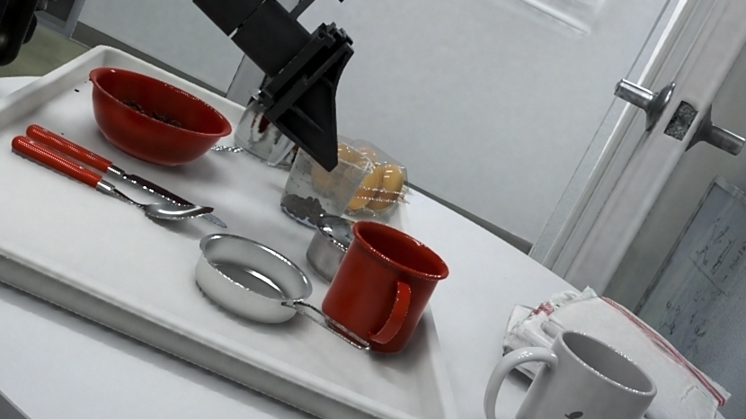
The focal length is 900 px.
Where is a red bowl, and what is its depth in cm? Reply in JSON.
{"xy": [153, 135], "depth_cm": 89.7}
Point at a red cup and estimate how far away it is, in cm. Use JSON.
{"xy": [392, 294], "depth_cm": 73.0}
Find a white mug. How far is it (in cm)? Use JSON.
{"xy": [585, 373], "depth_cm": 66.2}
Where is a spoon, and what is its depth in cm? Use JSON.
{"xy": [32, 150], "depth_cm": 80.4}
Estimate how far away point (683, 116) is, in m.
1.323
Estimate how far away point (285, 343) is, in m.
0.691
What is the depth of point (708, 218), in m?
1.820
